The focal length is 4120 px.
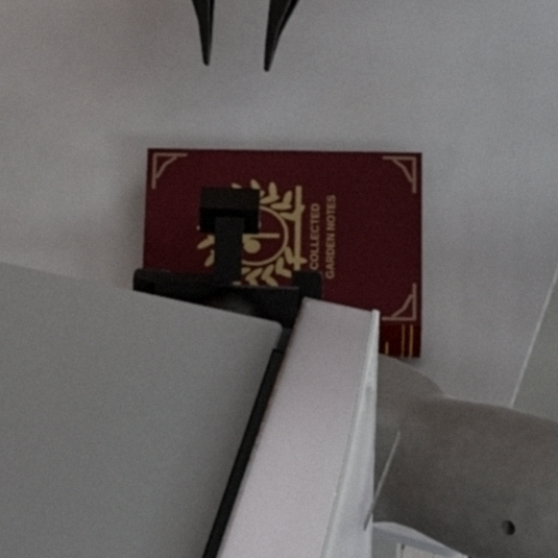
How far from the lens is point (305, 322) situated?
2187 millimetres

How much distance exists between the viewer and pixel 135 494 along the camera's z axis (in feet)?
7.09

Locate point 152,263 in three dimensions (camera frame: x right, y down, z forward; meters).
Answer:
(-0.095, -0.012, 3.097)

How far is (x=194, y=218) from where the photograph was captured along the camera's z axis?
3.12 meters

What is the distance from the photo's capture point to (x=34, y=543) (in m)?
2.14

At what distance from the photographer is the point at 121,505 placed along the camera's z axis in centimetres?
215.7

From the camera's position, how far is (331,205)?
10.255 ft

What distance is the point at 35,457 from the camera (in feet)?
7.13

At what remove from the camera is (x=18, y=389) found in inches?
86.47

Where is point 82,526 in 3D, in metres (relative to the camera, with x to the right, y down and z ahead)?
(-0.102, 0.129, 2.150)

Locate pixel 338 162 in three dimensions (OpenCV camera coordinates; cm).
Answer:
(4.5, -8.9, 314.8)

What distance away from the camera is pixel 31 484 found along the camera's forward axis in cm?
216.4

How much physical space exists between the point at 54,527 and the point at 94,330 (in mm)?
124
